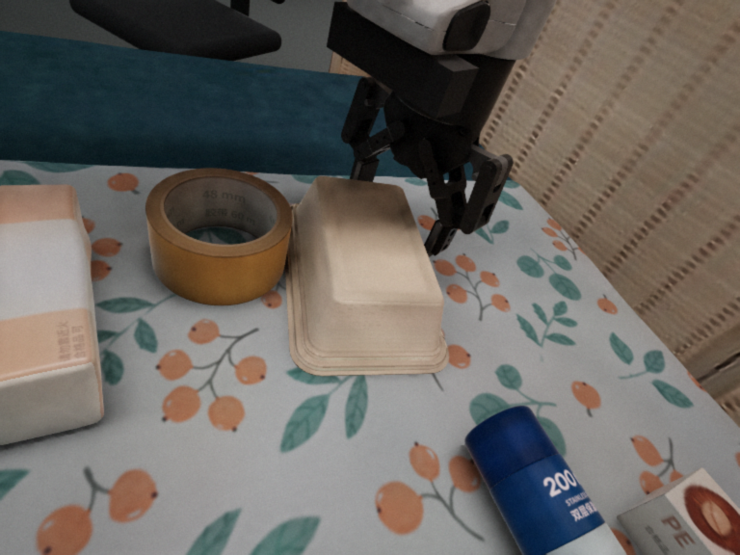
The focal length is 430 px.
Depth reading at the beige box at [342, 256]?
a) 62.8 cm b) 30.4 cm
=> b
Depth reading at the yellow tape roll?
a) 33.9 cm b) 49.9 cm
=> a
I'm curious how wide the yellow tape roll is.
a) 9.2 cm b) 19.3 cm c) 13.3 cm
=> a
